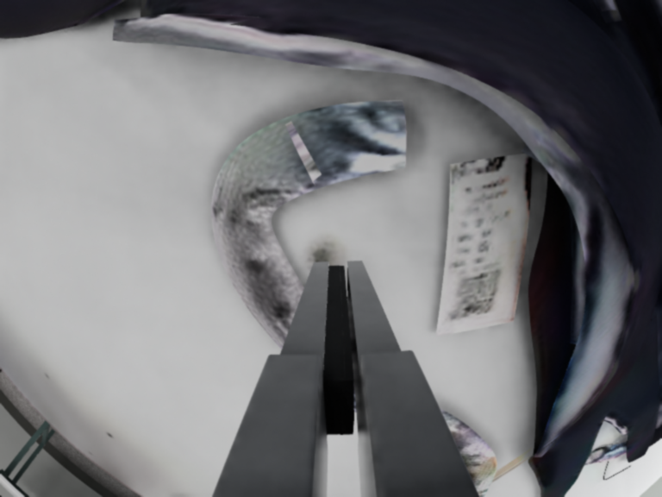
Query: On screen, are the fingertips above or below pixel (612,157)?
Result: below
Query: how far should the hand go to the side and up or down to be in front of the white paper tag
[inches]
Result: 2.3 in right, 0.8 in up
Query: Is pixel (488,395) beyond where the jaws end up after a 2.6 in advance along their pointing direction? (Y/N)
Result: N
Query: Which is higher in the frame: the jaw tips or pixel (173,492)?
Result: the jaw tips
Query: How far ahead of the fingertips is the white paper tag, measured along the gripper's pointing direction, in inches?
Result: 1.0 in
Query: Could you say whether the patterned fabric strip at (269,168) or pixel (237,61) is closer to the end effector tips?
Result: the patterned fabric strip
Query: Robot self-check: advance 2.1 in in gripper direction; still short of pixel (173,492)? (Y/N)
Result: N
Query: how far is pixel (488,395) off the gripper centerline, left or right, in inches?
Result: 3.2 in right
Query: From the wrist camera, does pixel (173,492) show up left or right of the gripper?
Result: left
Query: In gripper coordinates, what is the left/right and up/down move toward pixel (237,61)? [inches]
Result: 1.4 in left, 2.8 in up
